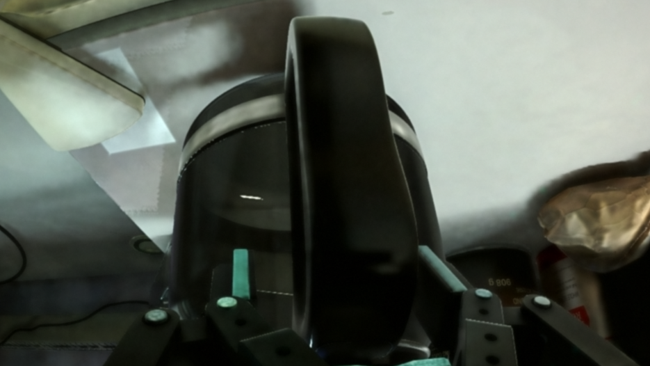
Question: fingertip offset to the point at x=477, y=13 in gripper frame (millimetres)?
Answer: It's 84 mm right, 105 mm up and 62 mm forward.

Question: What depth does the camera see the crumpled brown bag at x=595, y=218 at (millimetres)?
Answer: About 300 mm.

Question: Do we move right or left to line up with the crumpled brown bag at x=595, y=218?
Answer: Should be right.

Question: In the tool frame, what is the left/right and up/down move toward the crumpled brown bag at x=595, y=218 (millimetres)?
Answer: Aligning the claw with the crumpled brown bag at x=595, y=218 in gripper coordinates takes 249 mm right and 27 mm down.

